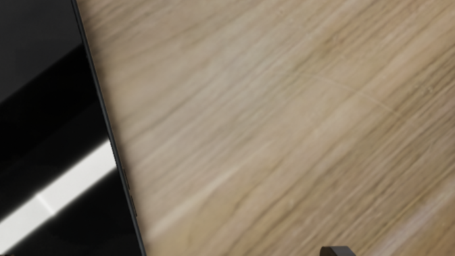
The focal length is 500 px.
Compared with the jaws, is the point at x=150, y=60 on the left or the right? From what I can see, left.
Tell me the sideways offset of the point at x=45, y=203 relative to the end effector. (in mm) It comes to 62 millimetres to the left.
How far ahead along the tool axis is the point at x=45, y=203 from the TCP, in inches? 4.0 inches along the approach axis.
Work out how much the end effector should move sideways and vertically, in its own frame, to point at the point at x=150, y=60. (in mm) It's 10 millimetres to the left and 61 millimetres up.
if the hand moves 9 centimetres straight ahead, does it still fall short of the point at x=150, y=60 Yes.
